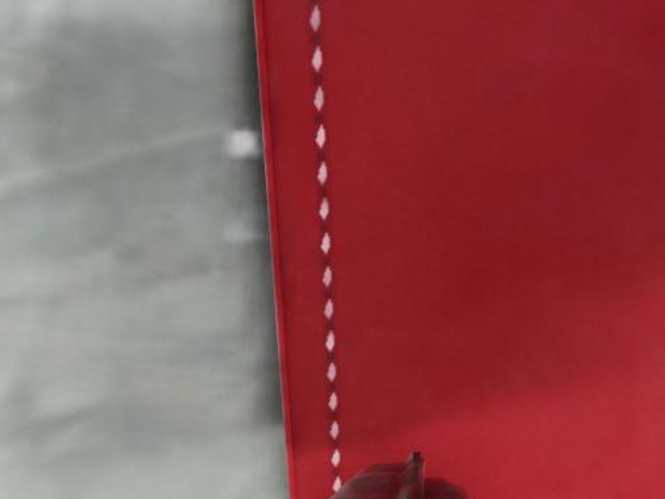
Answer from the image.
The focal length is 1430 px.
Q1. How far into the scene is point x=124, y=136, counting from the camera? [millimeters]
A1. 103

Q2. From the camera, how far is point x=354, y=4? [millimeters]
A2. 99

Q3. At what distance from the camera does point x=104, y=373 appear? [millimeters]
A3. 114

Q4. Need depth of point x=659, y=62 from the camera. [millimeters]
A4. 107

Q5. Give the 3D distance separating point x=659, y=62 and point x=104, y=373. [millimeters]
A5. 50

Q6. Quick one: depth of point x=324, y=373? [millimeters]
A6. 116

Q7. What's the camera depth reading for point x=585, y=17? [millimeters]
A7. 103

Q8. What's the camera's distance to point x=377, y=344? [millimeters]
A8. 116

